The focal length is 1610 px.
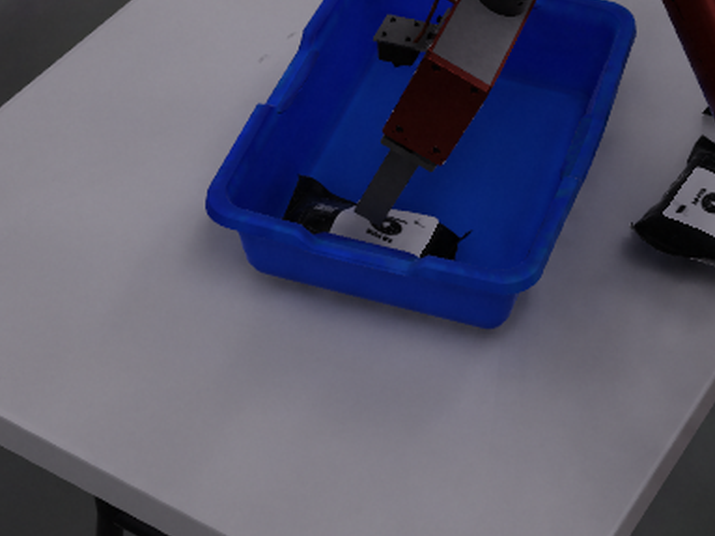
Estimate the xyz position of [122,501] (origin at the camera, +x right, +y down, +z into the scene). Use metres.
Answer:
(-0.151, 0.150, 1.058)

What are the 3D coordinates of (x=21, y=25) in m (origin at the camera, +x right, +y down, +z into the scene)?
(-0.532, -0.386, 2.601)

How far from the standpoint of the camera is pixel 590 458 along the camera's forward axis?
104.1cm

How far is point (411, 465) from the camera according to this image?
1.041 metres

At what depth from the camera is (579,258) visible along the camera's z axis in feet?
3.823

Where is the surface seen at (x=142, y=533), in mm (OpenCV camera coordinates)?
(-187, 232, 1436)

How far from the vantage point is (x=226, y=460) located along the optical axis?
3.437ft

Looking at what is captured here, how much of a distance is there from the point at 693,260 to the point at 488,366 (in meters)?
0.184

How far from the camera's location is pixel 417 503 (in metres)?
1.021

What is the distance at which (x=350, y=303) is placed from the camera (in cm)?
113.9

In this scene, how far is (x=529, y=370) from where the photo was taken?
1.093 m

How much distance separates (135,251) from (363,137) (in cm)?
20.2

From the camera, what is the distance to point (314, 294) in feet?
3.760

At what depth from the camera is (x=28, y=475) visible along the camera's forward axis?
199.0 centimetres

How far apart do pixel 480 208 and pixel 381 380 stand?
179 mm
